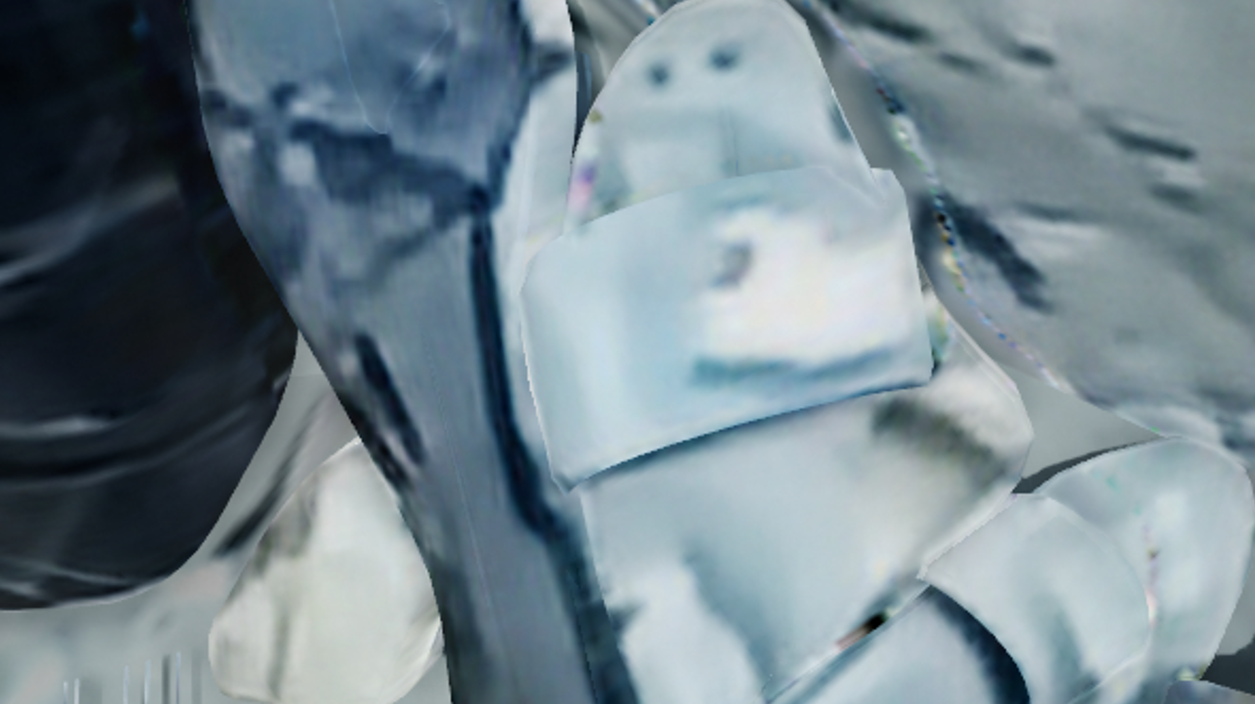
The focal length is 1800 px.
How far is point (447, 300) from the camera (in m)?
0.432
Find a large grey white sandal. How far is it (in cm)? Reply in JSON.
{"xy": [722, 288], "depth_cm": 39.9}
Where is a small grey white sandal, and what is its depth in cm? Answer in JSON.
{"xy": [1007, 700], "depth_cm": 45.3}
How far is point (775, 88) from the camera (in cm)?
41.7
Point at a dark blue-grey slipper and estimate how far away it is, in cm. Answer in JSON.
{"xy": [371, 205], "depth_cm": 43.9}
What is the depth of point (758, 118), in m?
0.419
